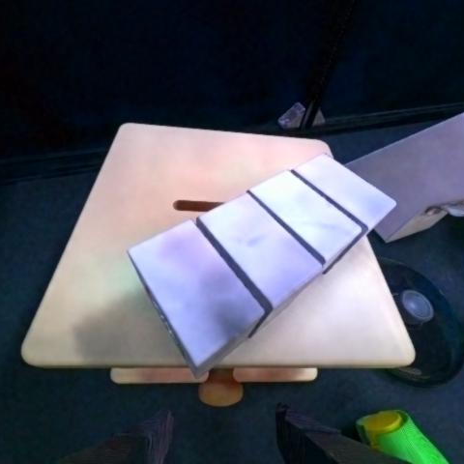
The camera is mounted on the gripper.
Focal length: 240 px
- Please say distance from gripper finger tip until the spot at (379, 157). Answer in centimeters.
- 26.5cm
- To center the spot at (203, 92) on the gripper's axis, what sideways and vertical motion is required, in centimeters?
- 2.9cm left; 25.8cm up
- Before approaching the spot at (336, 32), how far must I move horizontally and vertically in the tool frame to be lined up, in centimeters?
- 12.2cm right; 31.0cm up
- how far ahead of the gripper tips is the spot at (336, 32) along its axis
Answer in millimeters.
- 144mm
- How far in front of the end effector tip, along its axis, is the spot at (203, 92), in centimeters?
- 16.9cm
